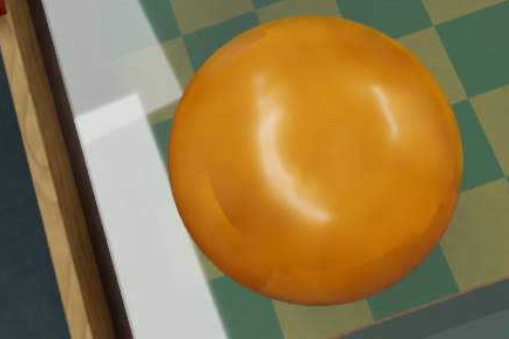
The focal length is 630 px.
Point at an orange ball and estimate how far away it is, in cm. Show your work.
Pixel: (289, 176)
Endpoints: (168, 160), (463, 160)
Size in pixels = 463 - 168 = 295 px
True size ~ 7.1 cm
Distance = focal length * true size / size in pixels = 630 * 7.1 / 295 = 15.2 cm
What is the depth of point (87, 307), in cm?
17.5
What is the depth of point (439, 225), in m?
0.15
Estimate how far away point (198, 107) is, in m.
0.15
